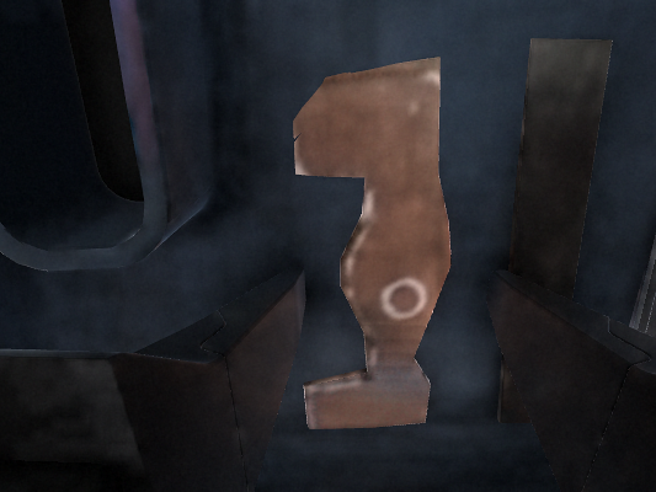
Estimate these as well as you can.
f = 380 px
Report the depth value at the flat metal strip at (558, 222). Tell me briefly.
Maybe 10.0 cm.
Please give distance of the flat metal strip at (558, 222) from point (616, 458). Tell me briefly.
Just about 6.1 cm.
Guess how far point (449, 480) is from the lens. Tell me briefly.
11.9 cm or so.
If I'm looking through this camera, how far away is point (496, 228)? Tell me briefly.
Around 10.4 cm.
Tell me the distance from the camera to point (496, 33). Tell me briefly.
8.5 cm, roughly.
